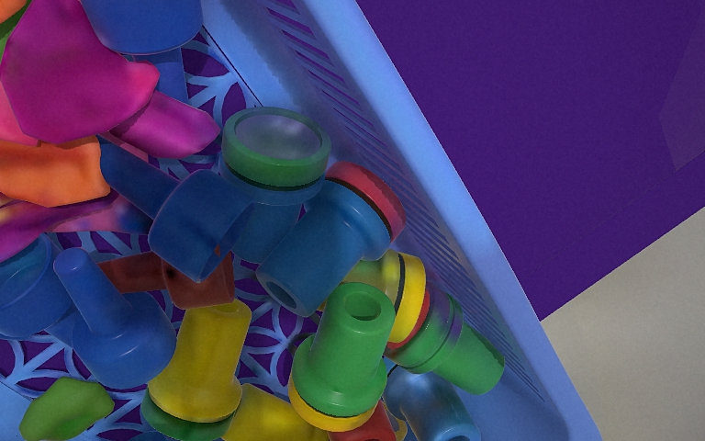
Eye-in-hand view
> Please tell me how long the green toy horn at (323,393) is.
~35 mm
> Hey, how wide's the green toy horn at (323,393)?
~22 mm
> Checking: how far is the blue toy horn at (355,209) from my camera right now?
~127 mm
